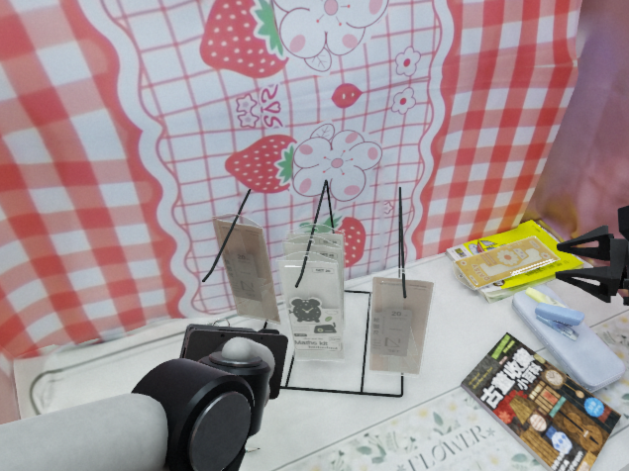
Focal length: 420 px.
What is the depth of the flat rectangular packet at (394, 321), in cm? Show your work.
True size ≈ 8.3 cm
Edges: (369, 319), (428, 325)
Size in pixels = sqrt((428 - 369)^2 + (325 - 319)^2) = 59 px
Depth = focal length * true size / size in pixels = 420 * 8.3 / 59 = 59.1 cm
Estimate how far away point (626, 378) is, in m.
0.711
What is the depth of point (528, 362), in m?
0.712
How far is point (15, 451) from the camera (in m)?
0.181
